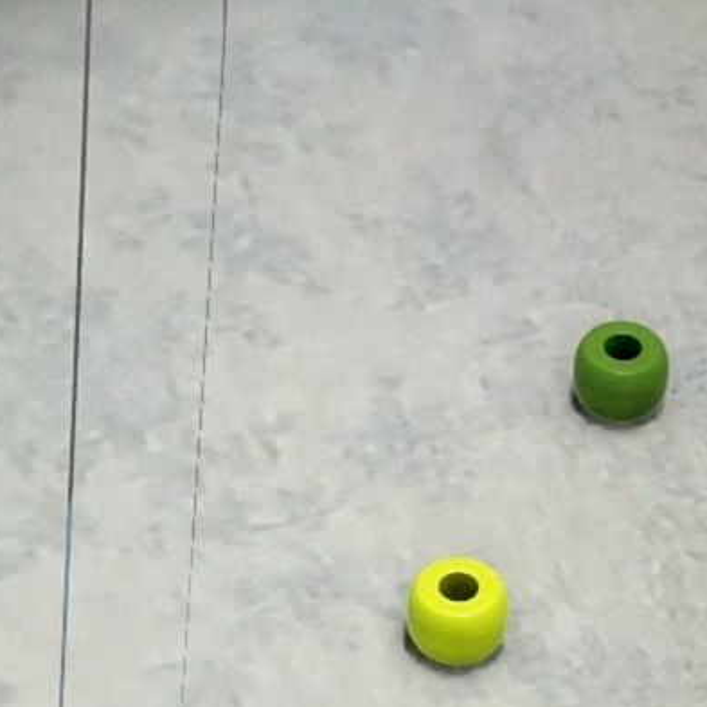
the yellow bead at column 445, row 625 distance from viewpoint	4.1ft.
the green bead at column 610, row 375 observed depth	4.3ft.
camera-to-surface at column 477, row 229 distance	4.6ft.
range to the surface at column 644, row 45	4.8ft.
